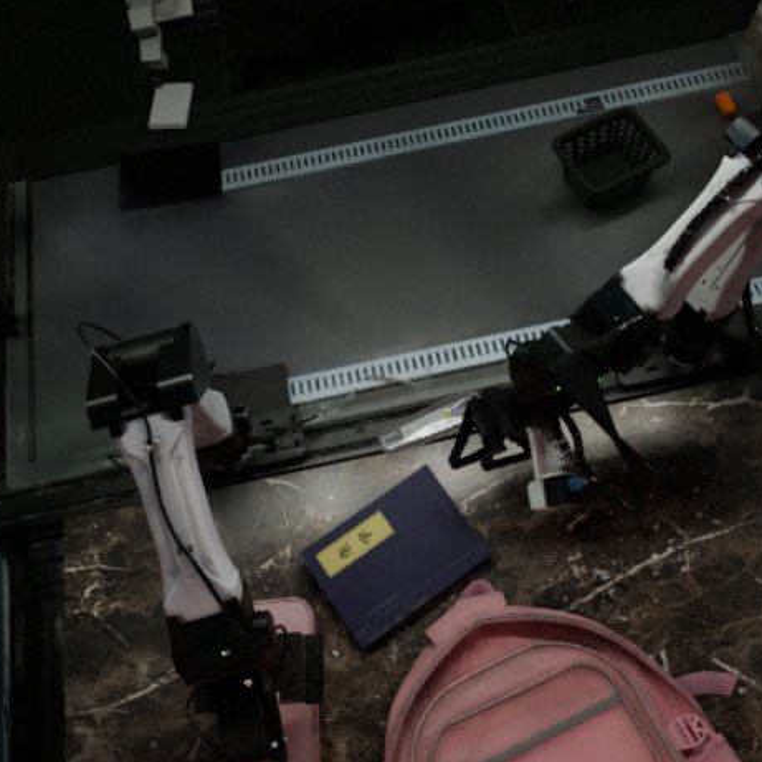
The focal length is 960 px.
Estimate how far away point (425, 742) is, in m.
1.025
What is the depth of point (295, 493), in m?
1.215
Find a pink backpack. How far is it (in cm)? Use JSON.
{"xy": [566, 754], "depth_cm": 100.6}
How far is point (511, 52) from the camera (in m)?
1.559
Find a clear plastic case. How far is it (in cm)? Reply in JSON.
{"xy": [453, 407], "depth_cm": 123.6}
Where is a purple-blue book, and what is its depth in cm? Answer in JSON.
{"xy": [397, 552], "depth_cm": 114.0}
